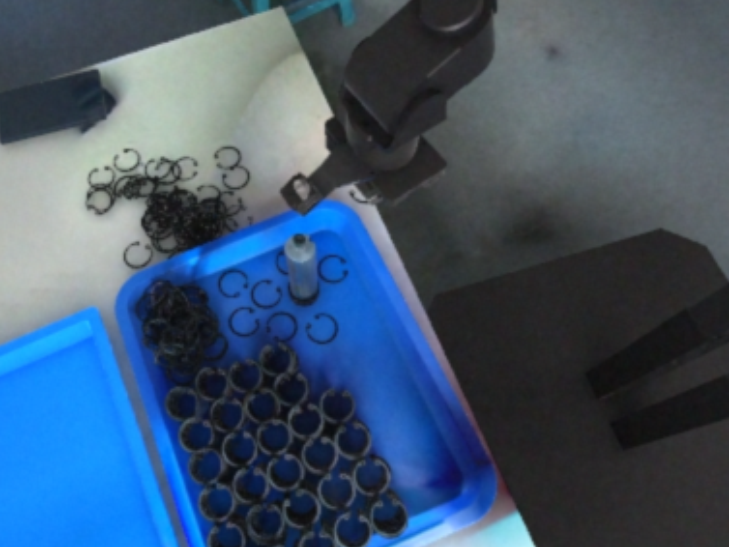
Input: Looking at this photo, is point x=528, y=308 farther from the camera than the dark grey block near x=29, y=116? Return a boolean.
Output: True
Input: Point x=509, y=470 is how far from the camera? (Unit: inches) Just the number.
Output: 44.0
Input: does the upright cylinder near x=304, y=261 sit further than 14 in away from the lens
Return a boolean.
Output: True
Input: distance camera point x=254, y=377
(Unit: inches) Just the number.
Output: 26.4
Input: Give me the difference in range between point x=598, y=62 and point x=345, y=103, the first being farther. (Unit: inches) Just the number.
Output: 52.0
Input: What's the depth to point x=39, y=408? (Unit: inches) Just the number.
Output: 25.2
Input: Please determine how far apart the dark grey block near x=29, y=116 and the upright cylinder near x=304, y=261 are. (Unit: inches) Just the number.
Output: 19.3
